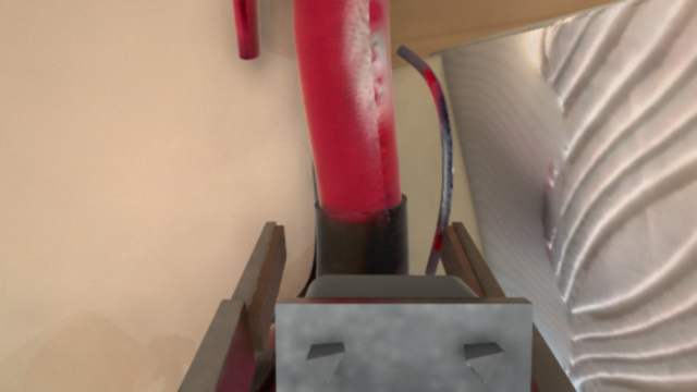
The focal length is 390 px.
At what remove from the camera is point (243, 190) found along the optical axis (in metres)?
0.20

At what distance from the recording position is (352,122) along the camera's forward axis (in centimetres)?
12.5

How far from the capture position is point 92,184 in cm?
22.3

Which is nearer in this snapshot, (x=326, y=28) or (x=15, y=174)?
(x=326, y=28)

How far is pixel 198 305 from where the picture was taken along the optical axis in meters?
0.24

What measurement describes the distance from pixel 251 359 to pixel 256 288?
0.02 m

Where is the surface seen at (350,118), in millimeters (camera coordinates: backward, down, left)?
(-125, -25, -1)

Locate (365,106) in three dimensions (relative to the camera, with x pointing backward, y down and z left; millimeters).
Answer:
(-125, -29, -5)

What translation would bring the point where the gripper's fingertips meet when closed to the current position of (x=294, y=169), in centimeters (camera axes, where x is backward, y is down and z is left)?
(-4.6, -3.1, 3.3)

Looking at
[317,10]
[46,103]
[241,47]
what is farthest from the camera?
[46,103]

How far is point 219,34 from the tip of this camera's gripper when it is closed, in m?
0.12

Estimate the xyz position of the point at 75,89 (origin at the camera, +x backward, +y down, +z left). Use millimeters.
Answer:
(-205, -56, 144)

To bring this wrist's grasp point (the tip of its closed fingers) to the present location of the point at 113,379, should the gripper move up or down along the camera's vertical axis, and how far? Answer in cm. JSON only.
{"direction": "down", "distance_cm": 11.1}

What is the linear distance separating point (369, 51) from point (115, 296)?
227 mm

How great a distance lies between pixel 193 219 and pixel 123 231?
0.05 m

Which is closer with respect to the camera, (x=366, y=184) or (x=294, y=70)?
(x=366, y=184)

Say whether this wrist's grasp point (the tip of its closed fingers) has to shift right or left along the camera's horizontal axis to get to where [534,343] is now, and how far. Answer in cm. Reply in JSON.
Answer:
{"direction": "right", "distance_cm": 3.7}

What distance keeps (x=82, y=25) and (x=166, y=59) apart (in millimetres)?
47

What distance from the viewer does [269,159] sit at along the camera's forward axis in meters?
0.20

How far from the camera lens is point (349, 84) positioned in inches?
4.79

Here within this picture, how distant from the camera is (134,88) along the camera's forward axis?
0.20 meters

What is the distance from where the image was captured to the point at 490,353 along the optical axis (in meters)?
0.04

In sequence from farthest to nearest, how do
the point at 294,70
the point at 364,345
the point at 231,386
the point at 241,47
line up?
1. the point at 294,70
2. the point at 241,47
3. the point at 231,386
4. the point at 364,345

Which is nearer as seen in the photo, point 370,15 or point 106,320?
point 370,15

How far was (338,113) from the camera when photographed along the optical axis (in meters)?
0.12

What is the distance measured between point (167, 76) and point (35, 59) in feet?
0.25

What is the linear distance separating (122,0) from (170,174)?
0.09m
